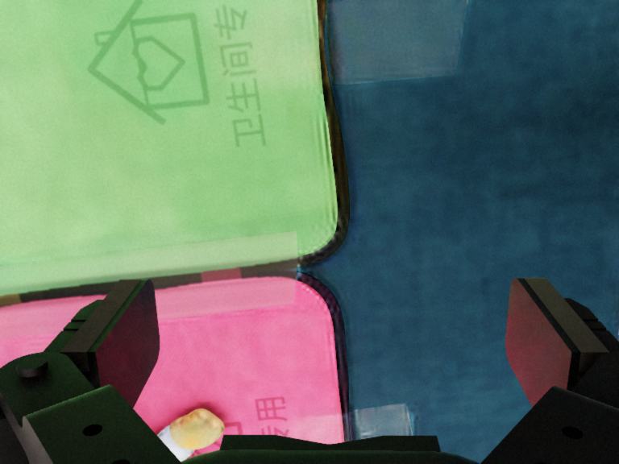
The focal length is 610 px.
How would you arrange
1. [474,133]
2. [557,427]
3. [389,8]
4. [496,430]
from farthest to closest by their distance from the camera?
1. [496,430]
2. [474,133]
3. [389,8]
4. [557,427]

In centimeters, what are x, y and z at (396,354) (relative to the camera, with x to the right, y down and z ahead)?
(6.7, 9.3, 46.4)

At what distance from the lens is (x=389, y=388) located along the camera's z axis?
474mm

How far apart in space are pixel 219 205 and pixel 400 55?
0.157 meters

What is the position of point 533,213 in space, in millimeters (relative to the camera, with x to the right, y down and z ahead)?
(158, -13, 428)

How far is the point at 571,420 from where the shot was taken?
3.12 inches

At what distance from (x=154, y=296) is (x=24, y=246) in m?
0.328

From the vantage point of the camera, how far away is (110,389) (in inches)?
3.47

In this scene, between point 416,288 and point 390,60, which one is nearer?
point 390,60

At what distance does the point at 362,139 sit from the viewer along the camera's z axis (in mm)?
410

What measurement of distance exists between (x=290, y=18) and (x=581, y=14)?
7.27 inches

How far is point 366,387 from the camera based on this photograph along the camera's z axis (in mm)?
474

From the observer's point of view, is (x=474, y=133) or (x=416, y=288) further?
(x=416, y=288)

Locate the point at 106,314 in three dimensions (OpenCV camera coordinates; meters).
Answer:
(-0.042, 0.017, 0.125)

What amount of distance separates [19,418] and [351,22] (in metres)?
0.344

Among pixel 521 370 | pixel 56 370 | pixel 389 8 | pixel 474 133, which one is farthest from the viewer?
pixel 474 133

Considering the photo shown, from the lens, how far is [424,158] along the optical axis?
415 millimetres

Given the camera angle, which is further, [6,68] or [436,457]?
[6,68]

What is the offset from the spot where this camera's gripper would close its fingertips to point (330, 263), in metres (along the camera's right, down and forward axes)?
(0.010, 0.004, 0.286)

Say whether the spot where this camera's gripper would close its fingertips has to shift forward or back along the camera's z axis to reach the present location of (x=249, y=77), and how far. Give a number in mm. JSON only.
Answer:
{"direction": "forward", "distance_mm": 241}

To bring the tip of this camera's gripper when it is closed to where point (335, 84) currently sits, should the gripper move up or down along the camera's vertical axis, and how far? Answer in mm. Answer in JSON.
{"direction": "up", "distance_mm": 115}

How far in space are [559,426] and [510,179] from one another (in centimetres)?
36.3

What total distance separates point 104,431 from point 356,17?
351 millimetres

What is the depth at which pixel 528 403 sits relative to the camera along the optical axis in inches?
18.86

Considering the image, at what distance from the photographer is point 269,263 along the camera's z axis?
1.428 feet

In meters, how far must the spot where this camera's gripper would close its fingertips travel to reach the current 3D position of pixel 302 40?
0.273

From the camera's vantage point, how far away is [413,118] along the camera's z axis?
406mm
